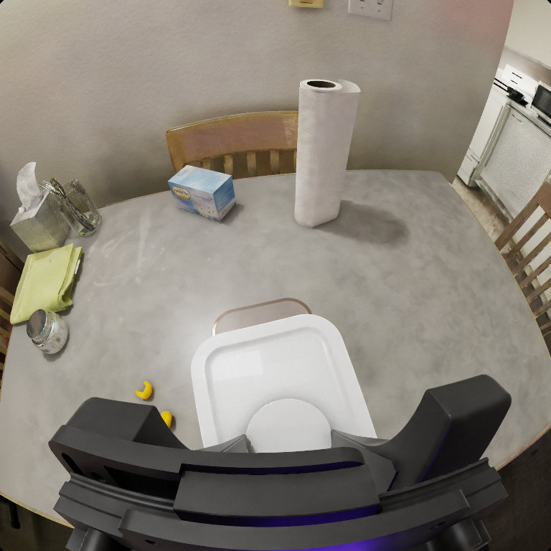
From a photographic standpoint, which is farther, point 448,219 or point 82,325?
point 448,219

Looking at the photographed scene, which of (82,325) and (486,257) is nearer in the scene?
(82,325)

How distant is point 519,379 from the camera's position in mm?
329

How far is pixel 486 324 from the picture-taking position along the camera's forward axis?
399mm

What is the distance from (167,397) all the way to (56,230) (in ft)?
1.688

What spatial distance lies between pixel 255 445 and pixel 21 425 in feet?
1.791

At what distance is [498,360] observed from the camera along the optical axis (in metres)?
0.356

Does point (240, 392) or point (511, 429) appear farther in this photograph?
point (511, 429)

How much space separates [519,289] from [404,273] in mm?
323

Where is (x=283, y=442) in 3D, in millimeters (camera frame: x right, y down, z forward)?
(4, 95, 131)

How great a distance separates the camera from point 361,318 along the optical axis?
1.385 feet

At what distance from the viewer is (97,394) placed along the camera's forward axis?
0.346 m

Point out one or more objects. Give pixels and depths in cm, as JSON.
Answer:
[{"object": "yellow green cloth", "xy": [46, 287], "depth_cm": 43.3}, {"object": "chair", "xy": [526, 212], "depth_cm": 61.9}, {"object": "white paper towel roll", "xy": [328, 159], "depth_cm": 40.9}, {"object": "clear glass jar", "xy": [84, 222], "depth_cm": 50.9}, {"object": "light blue tea box", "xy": [215, 194], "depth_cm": 49.4}]

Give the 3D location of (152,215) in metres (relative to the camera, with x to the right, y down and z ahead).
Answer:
(-0.292, -0.142, 0.576)

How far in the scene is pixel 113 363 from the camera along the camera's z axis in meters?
0.380

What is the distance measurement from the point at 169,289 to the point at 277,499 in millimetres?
474

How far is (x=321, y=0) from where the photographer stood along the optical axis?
1.184 feet

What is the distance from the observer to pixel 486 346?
14.73 inches
